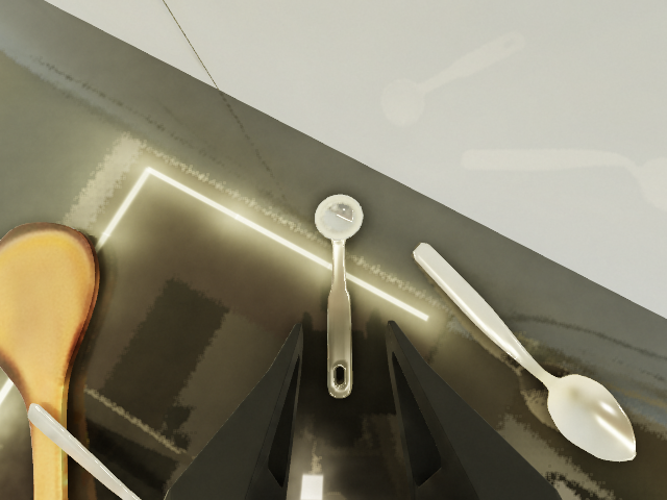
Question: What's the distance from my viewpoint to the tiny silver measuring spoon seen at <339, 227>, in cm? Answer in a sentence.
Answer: The camera is 14.4 centimetres from the tiny silver measuring spoon seen at <339, 227>.

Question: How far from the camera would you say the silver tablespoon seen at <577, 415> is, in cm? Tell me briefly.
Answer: Roughly 13.1 centimetres from the viewpoint.

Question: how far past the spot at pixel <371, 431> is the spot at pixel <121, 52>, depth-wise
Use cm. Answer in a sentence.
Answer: The spot at pixel <121, 52> is farther by 2.7 centimetres.

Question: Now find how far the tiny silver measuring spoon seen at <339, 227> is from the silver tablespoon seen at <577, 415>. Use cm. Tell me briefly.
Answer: About 17.7 centimetres.

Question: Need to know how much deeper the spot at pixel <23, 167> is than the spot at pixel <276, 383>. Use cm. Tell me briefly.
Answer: by 6.8 centimetres

